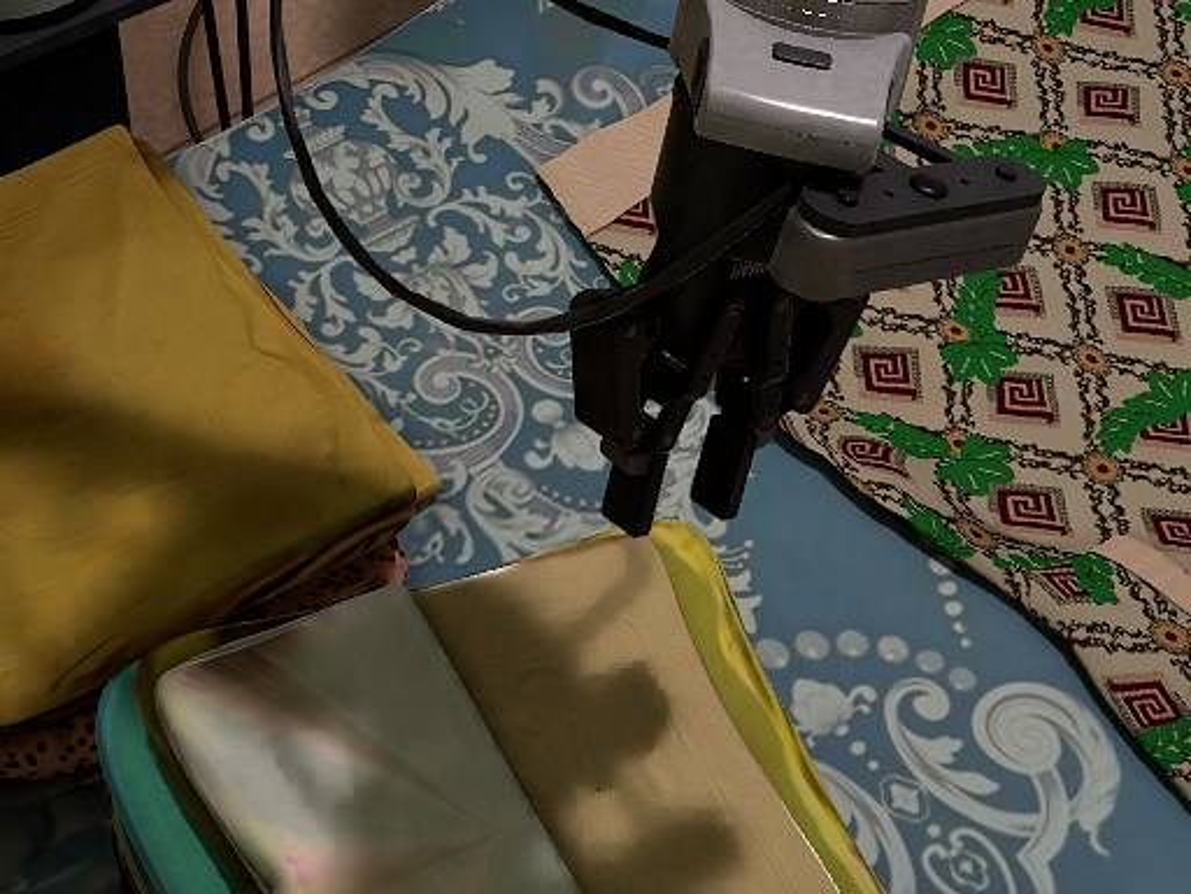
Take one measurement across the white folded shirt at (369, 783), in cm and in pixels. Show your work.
Actual size: about 12.0 cm
Opposite edges: (239, 858), (483, 719)
Size in the image = sqrt((483 - 239)^2 + (858 - 719)^2) = 281 px
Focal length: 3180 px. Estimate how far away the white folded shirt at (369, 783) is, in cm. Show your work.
Distance = focal length * actual size / size in the image = 3180 * 12.0 / 281 = 135.8 cm
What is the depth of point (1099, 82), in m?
1.748
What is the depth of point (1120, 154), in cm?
171.9
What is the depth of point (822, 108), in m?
1.090
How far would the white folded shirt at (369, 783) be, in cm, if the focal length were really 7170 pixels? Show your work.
Distance = focal length * actual size / size in the image = 7170 * 12.0 / 281 = 306.2 cm
